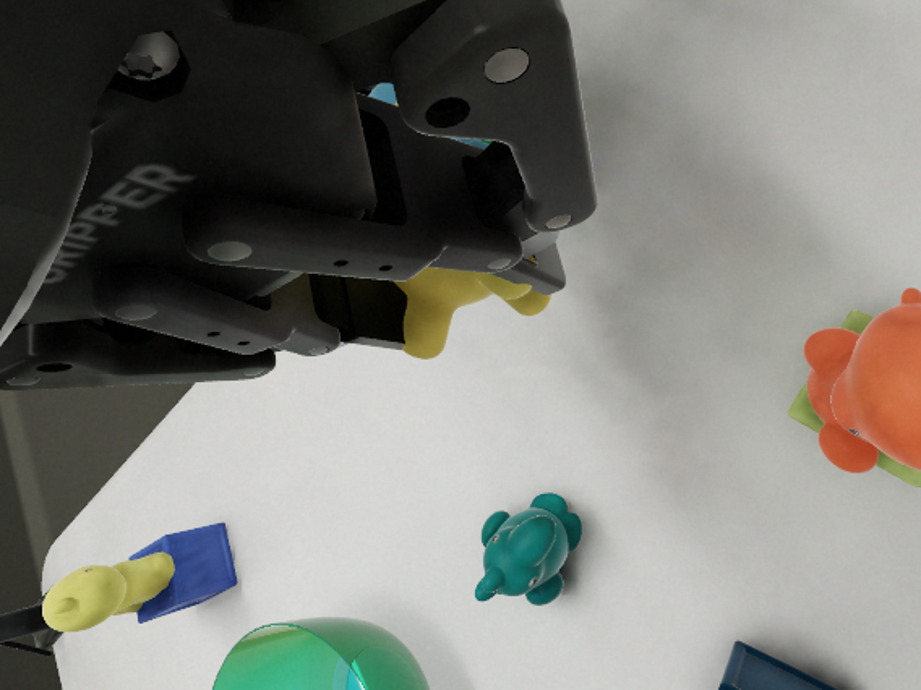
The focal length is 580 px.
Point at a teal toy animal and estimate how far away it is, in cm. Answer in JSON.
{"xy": [532, 532], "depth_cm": 29.9}
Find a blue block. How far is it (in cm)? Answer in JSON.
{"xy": [201, 572], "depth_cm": 46.5}
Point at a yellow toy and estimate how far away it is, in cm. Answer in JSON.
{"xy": [145, 579], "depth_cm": 43.1}
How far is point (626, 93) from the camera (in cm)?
37.0
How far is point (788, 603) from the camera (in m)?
0.293
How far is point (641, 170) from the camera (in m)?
0.359
